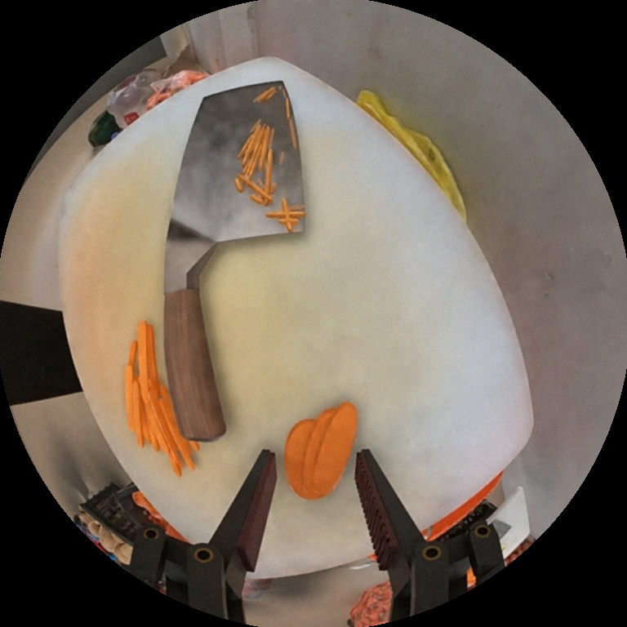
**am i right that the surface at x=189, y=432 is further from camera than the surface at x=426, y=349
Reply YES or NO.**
NO

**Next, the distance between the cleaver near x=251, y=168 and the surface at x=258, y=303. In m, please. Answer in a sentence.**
The direct distance between the cleaver near x=251, y=168 and the surface at x=258, y=303 works out to 0.089 metres.

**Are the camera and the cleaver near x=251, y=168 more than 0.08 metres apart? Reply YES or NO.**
YES

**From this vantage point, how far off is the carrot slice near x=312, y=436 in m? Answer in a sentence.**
From where the picture was taken, the carrot slice near x=312, y=436 is about 0.110 metres away.

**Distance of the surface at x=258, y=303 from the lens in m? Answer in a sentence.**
The distance from the camera to the surface at x=258, y=303 is 0.120 metres.

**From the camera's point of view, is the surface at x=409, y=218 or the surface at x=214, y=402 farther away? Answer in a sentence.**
Between the surface at x=214, y=402 and the surface at x=409, y=218, the more distant from the lens is the surface at x=409, y=218.

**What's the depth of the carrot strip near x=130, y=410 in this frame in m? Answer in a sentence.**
The carrot strip near x=130, y=410 is at a depth of 0.110 metres.

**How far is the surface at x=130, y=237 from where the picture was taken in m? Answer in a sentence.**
The scene depth at the surface at x=130, y=237 is 0.123 metres.

